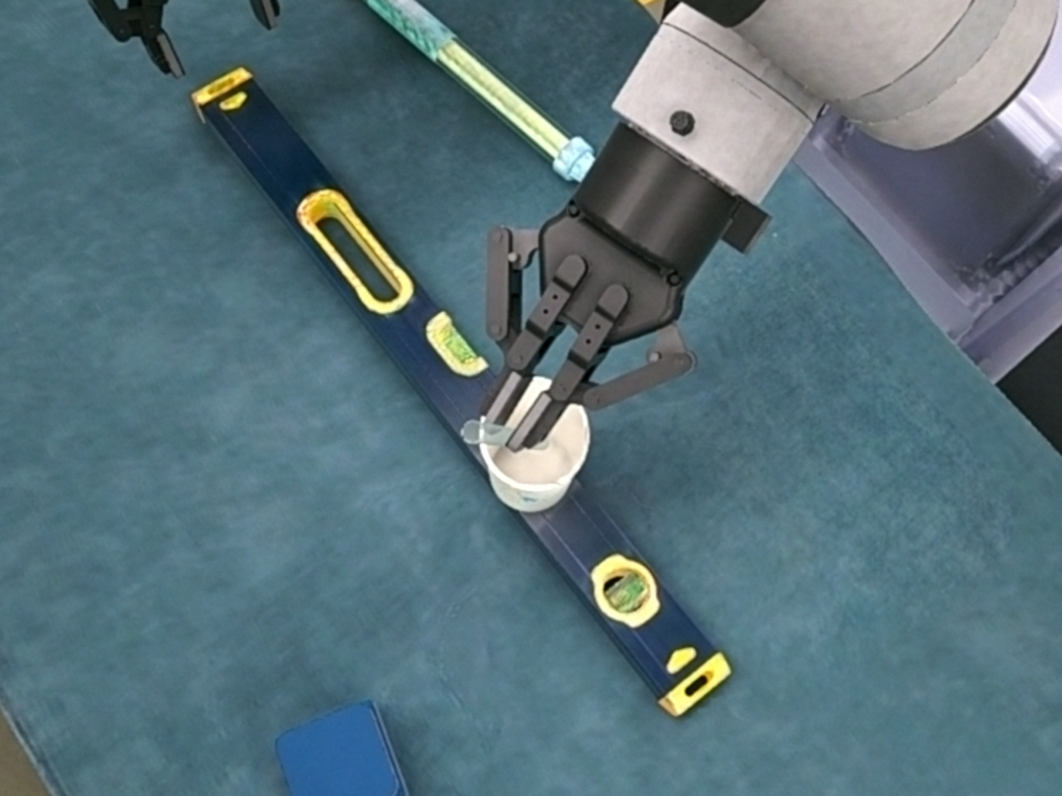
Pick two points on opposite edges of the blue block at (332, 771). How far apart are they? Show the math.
Actual size ≈ 6.4 cm
Edge pixels: (289, 789), (391, 748)
Size in pixels = √((391 − 289)² + (789 − 748)²) = 110 px
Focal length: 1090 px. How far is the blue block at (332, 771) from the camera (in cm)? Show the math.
Distance = focal length × actual size / size in pixels = 1090 × 6.4 / 110 = 63.4 cm
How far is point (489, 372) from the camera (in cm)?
76.9
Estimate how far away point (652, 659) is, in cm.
70.7
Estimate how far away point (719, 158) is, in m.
0.50
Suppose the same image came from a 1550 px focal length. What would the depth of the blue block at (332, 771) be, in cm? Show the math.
Distance = focal length × actual size / size in pixels = 1550 × 6.4 / 110 = 90.2 cm
